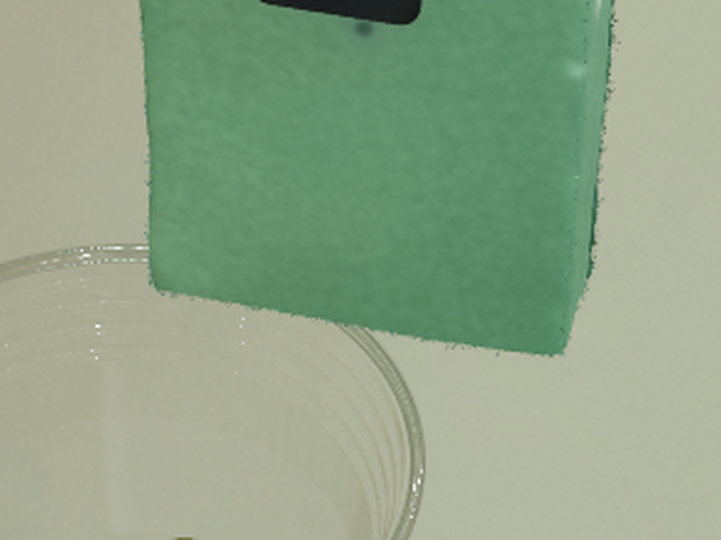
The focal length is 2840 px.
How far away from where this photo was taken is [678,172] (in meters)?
0.591

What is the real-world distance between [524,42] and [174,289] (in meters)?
0.069

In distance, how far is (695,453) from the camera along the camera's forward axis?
532 millimetres

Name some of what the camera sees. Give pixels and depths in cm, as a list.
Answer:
- green sponge [311, 116]: 37.1 cm

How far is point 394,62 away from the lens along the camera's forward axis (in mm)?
362

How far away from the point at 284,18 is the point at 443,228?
3.7cm

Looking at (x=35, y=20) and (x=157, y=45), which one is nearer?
(x=157, y=45)

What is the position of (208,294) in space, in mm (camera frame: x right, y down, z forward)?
(-21, 3, 395)

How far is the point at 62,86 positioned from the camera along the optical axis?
0.613 meters

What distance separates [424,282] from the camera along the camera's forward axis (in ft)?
1.260

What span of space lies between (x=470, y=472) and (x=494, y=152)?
169 mm

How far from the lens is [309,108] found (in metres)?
0.370

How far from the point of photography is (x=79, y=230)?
0.578 metres

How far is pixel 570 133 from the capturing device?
36.3 cm

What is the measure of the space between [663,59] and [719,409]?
4.22 inches

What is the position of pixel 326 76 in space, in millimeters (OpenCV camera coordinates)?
(-4, -25, 366)

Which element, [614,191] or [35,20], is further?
[35,20]
